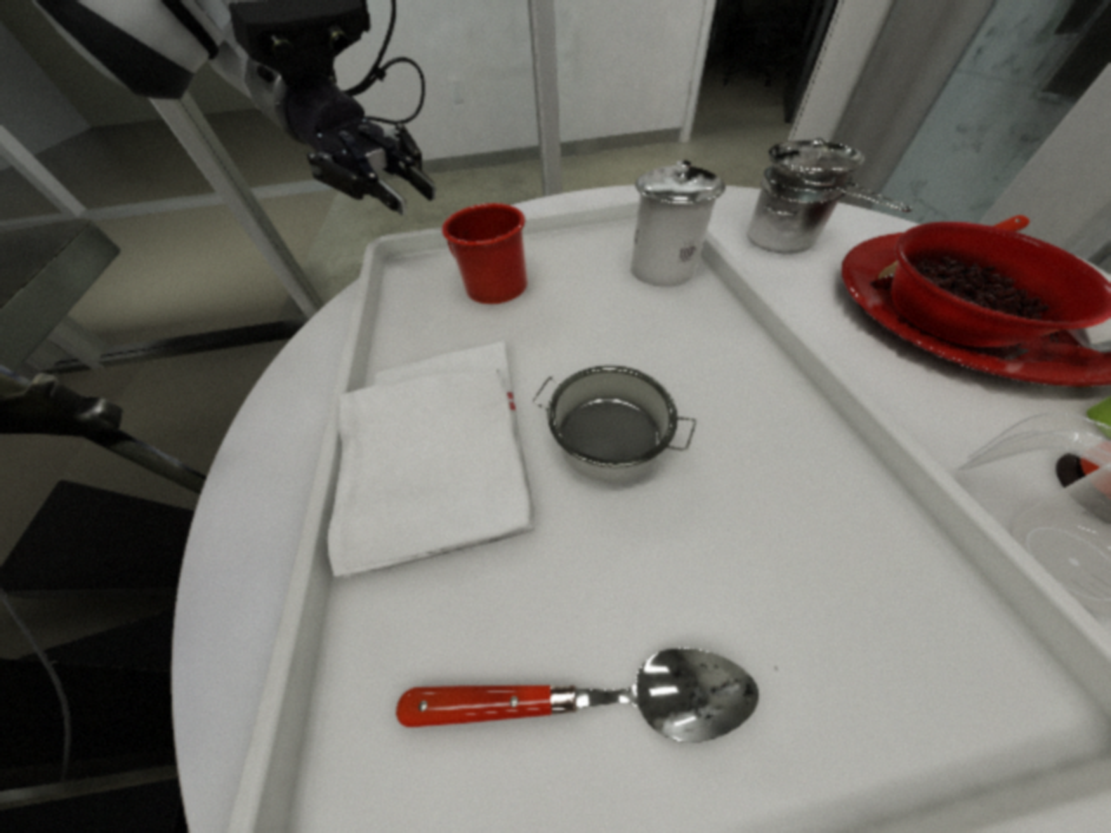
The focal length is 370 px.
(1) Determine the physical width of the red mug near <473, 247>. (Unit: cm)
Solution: 8.0
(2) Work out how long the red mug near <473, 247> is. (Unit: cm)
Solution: 11.5
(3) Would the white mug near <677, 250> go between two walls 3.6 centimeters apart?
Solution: no
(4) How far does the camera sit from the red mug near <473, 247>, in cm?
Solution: 38.5
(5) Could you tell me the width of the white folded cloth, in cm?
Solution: 14.6
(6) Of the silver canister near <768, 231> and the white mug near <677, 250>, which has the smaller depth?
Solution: white mug
